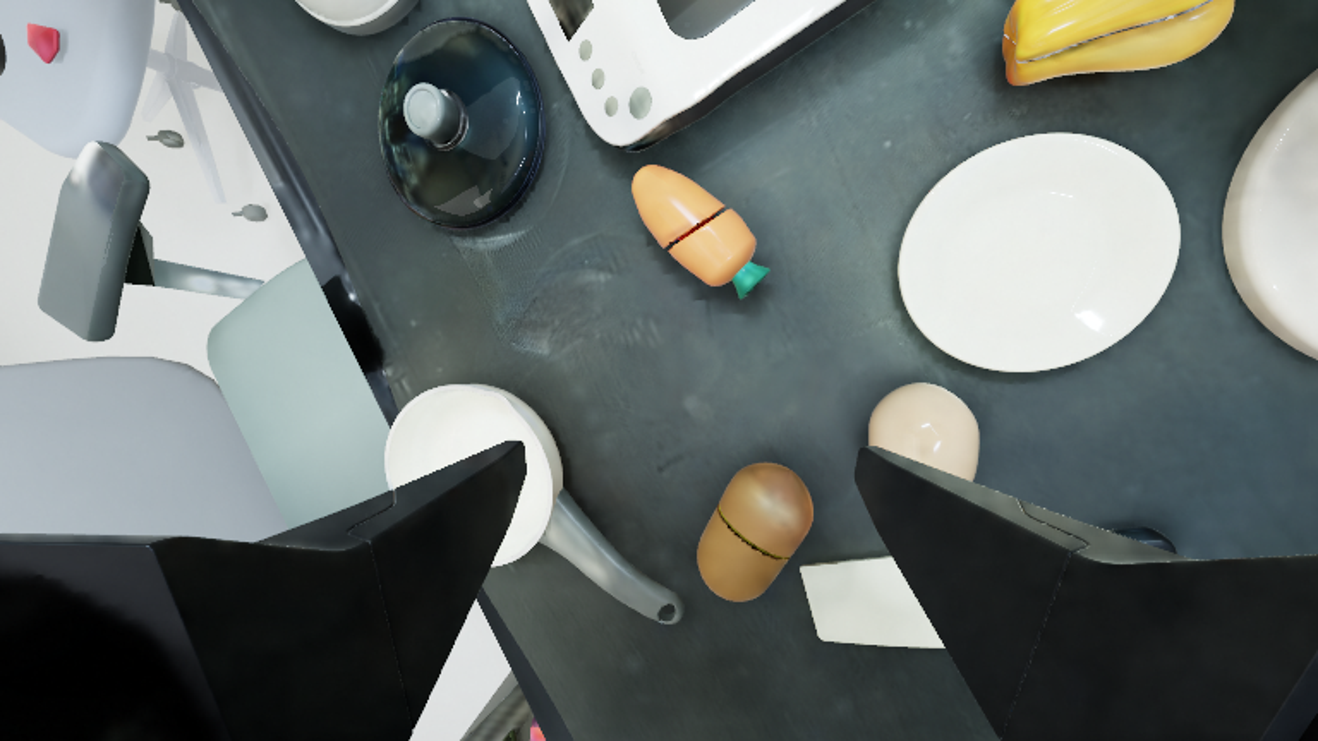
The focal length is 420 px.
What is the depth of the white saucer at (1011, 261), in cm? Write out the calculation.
Physical size ≈ 9.8 cm
Edge pixels: (987, 149), (1090, 356)
Apparent size = sqrt((1090 - 987)^2 + (356 - 149)^2) = 231 px
Distance from the camera = focal length * physical size / apparent size = 420 * 9.8 / 231 = 17.8 cm
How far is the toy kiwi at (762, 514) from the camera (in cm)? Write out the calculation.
Physical size ≈ 4.0 cm
Edge pixels: (746, 540), (792, 471)
Apparent size = sqrt((792 - 746)^2 + (540 - 471)^2) = 83 px
Distance from the camera = focal length * physical size / apparent size = 420 * 4.0 / 83 = 20.2 cm
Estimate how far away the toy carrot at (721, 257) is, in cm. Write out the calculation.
Physical size ≈ 3.2 cm
Edge pixels: (700, 279), (749, 230)
Apparent size = sqrt((749 - 700)^2 + (279 - 230)^2) = 69 px
Distance from the camera = focal length * physical size / apparent size = 420 * 3.2 / 69 = 19.5 cm
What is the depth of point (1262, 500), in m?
0.176
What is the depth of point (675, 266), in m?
0.229
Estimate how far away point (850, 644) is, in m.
0.233
